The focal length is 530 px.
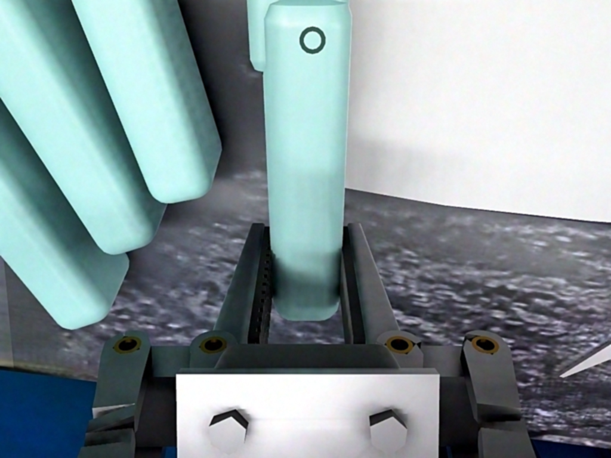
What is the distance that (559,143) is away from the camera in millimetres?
220

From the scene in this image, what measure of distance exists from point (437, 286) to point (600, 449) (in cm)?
116.2

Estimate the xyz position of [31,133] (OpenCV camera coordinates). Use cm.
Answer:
(-8.9, -3.1, 17.1)

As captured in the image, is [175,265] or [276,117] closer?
[276,117]

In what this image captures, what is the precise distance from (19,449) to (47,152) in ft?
4.904

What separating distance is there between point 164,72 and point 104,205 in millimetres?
53

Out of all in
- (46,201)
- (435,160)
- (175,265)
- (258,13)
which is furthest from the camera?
(175,265)

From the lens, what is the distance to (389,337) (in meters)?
0.121

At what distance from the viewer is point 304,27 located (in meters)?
0.129

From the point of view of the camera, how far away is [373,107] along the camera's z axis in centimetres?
21.3

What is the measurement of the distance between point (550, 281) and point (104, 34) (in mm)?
220

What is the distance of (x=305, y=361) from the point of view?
0.064 meters

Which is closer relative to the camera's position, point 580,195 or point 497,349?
point 497,349

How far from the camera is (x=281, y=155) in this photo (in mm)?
148

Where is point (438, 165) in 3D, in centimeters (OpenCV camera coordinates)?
(5.6, -2.7, 22.4)

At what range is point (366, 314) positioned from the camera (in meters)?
0.137

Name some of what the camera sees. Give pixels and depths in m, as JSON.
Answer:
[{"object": "thin white strip", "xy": [596, 357], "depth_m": 0.273}, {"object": "mint green handheld fan", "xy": [301, 160], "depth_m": 0.148}]

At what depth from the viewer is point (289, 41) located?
0.430 feet
